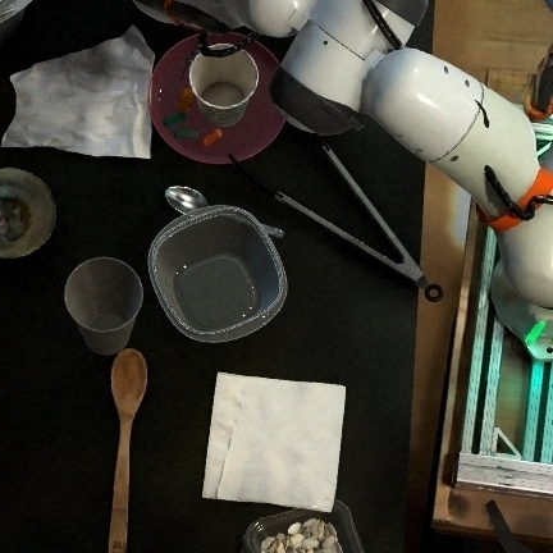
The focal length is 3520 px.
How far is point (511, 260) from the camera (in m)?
4.051
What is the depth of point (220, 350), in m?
4.517
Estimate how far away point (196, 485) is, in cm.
446.4
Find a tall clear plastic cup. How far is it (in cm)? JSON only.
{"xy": [103, 320], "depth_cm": 453.3}
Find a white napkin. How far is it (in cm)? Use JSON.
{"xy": [293, 420], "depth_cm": 448.1}
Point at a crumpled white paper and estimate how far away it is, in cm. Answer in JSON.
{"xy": [74, 88], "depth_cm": 462.7}
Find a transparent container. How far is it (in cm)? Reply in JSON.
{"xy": [220, 251], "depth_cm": 455.5}
